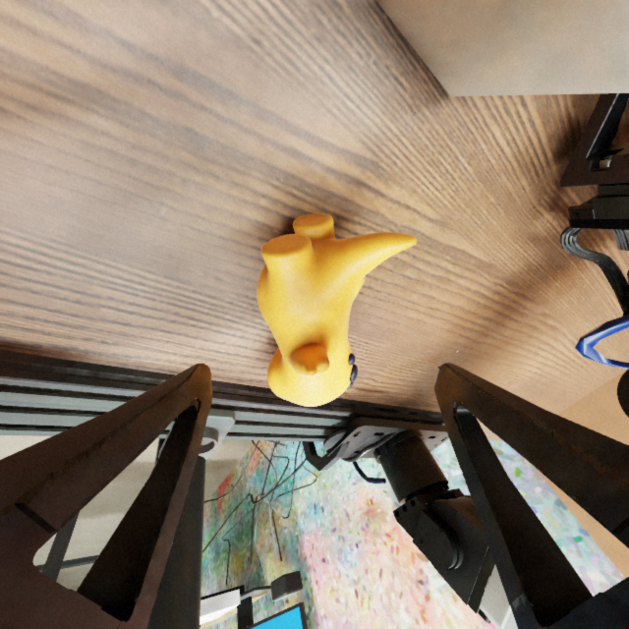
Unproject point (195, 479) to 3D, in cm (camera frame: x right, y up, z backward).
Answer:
(-8.7, -12.0, -18.6)

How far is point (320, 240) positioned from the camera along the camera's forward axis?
0.137 metres

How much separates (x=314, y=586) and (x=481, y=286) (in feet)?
4.698

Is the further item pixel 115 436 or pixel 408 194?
pixel 408 194

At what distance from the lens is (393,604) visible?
0.812m

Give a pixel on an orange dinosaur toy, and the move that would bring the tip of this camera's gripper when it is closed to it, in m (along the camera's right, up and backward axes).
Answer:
(314, 297), offset (-0.004, 0.032, -0.023)

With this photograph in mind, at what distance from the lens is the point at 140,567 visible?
6.4 centimetres

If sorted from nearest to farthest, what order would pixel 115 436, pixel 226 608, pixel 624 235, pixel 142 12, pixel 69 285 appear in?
1. pixel 115 436
2. pixel 142 12
3. pixel 69 285
4. pixel 624 235
5. pixel 226 608

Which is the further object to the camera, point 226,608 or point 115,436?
point 226,608

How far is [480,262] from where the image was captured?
226 mm

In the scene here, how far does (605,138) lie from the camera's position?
0.495 ft

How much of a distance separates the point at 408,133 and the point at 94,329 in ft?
0.737

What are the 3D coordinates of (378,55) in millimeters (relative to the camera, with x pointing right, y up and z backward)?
(30, 121, -120)

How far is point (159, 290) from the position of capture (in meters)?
0.160

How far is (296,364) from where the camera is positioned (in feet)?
0.436

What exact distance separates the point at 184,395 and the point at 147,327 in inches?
4.81

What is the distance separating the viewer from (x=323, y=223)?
0.140 metres

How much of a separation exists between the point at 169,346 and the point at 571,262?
386mm
